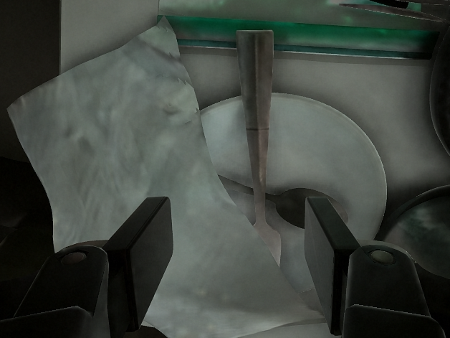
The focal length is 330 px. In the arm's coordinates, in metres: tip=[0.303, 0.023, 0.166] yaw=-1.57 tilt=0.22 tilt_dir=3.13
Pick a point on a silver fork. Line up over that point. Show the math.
Silver fork: pixel (254, 69)
Where the gripper would land: (244, 118)
Offset right in the image ~ 0.006 m
Offset up in the image ~ 0.032 m
Image right, in the arm's axes = (cos(yaw), sin(yaw)) = (cos(-1.57), sin(-1.57)) = (0.001, -1.000)
Image up, in the arm's axes = (-sin(yaw), cos(yaw)) = (1.000, 0.001)
Move = offset right * image right + offset up * image up = 0.006 * (0.001, -1.000) + 0.032 * (1.000, 0.001) = (0.032, -0.006) m
Target = tip + move = (0.303, 0.023) + (0.032, -0.006) = (0.335, 0.017) m
Distance to move = sqrt(0.032**2 + (-0.006)**2) = 0.033 m
Already lined up (within 0.02 m)? 0.033 >= 0.02, so no
